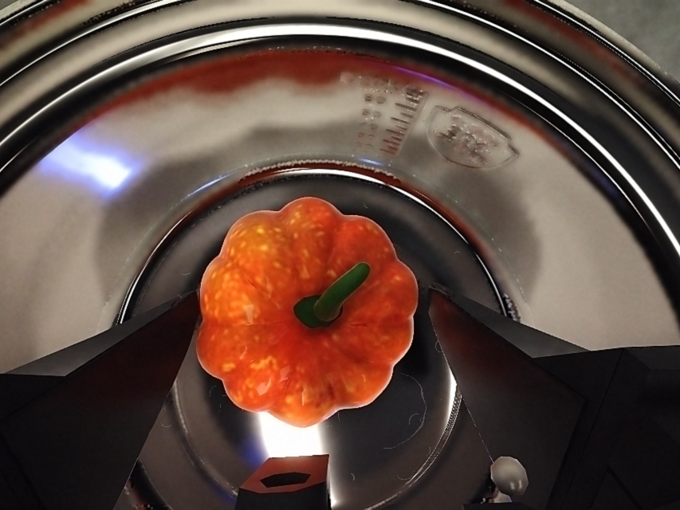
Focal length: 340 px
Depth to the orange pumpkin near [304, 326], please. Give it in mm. 109 millimetres.
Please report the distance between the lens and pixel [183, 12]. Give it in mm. 84 millimetres.
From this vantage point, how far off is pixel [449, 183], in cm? 14.3 centimetres.
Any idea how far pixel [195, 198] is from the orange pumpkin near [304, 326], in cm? 8.7 centimetres.
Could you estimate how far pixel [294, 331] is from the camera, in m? 0.109 metres.
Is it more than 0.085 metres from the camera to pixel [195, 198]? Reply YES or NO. YES.
